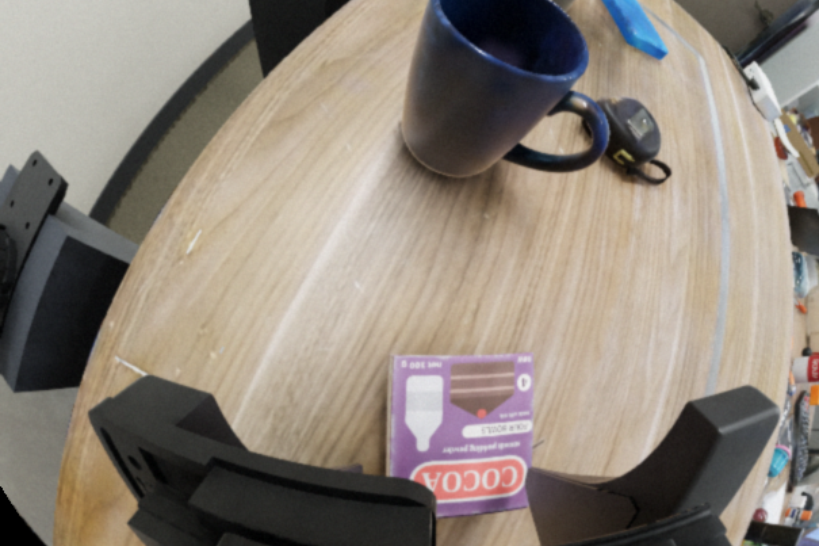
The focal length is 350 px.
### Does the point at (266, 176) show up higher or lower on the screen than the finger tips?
The point at (266, 176) is higher in the image.

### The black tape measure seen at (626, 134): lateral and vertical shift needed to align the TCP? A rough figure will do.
Just 14 cm to the right and 17 cm up.

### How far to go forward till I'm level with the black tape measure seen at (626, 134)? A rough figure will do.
15 cm.

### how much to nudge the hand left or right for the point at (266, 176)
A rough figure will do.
Should be 11 cm to the left.

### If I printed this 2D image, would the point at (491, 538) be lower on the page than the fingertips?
Yes.

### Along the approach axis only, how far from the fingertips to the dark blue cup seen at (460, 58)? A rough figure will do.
It's 3 cm.

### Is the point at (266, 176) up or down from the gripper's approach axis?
In gripper coordinates, the vertical direction toward the point at (266, 176) is up.

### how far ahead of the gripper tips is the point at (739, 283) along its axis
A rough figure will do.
Something like 18 cm.

